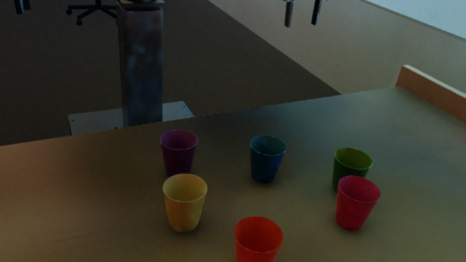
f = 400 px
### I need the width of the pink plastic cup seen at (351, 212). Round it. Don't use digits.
seven centimetres

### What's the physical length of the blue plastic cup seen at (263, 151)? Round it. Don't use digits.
ten centimetres

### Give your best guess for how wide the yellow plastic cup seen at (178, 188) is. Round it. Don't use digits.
seven centimetres

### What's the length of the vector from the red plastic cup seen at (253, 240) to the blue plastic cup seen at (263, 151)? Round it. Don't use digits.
twenty-six centimetres

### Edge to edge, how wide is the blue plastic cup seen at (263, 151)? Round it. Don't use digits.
seven centimetres

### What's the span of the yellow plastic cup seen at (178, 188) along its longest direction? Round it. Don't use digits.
ten centimetres

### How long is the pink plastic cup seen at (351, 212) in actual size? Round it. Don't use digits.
ten centimetres

